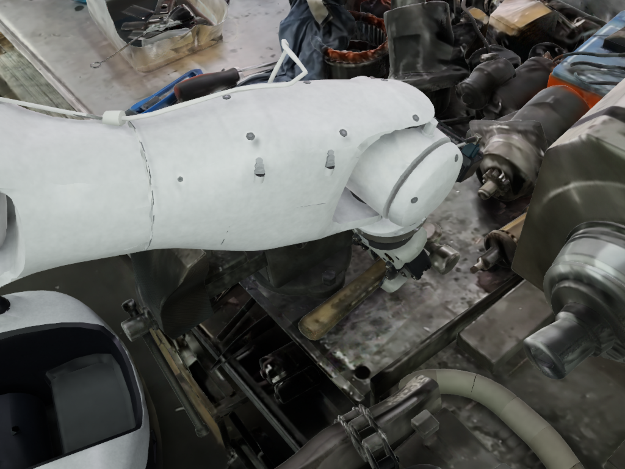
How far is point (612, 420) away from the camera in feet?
2.098

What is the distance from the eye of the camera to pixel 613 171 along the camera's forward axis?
494 mm

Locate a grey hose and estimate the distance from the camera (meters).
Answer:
(543,441), 0.598 meters

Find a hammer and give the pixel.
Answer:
[344, 304]

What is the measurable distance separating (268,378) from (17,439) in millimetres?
548

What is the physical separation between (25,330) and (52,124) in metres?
1.059

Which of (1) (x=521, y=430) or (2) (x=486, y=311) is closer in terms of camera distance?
(1) (x=521, y=430)

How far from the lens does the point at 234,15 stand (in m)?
1.180

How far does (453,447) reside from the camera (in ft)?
1.735

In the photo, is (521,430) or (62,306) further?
(62,306)

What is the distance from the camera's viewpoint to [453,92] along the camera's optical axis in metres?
0.990

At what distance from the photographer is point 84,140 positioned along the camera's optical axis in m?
0.378

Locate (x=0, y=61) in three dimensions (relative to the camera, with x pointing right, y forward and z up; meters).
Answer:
(-0.803, 1.763, 0.445)

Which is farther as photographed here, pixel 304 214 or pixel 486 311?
pixel 486 311

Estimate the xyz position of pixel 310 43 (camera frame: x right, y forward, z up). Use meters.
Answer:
(-0.002, 1.001, 0.279)

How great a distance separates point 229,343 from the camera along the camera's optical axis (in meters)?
1.130

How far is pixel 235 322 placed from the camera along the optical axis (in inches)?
44.77

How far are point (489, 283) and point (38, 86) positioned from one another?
4.361 feet

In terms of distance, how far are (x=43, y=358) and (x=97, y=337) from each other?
0.367ft
